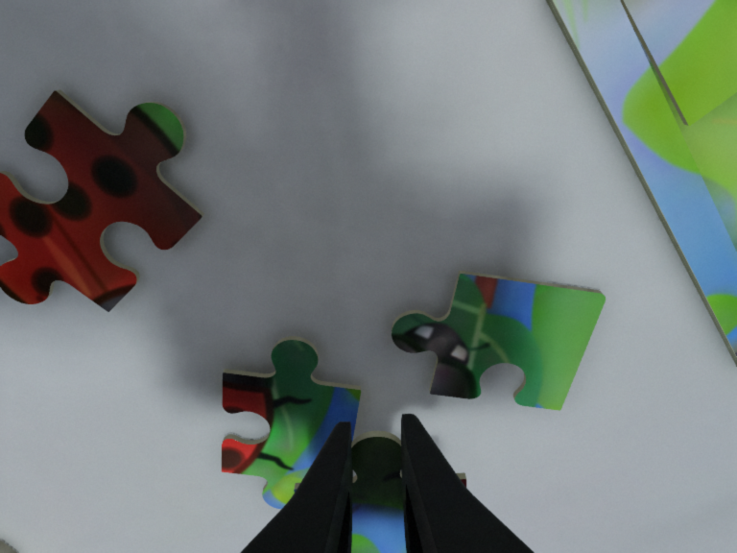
Query: distance camera the point at (661, 173)
Use meters.
Result: 0.117 m
Query: depth of the point at (588, 300)
Use meters.
Result: 0.135 m
Query: Work out how far the point at (653, 114) is from the camera's viewpoint. Use meters.
Result: 0.111 m
Query: Which is at a greater distance from the camera, the point at (459, 505) or the point at (655, 128)?
Result: The point at (655, 128)
Query: Depth-wise, the point at (655, 12) or the point at (11, 270): which comes first?
Result: The point at (655, 12)
Query: Measure the point at (655, 128) to the point at (459, 505), straight line. Use meters.
Result: 0.094 m
Query: Find the real distance, not the image one, between the point at (661, 173) and the point at (11, 270). Use meters.
Result: 0.167 m
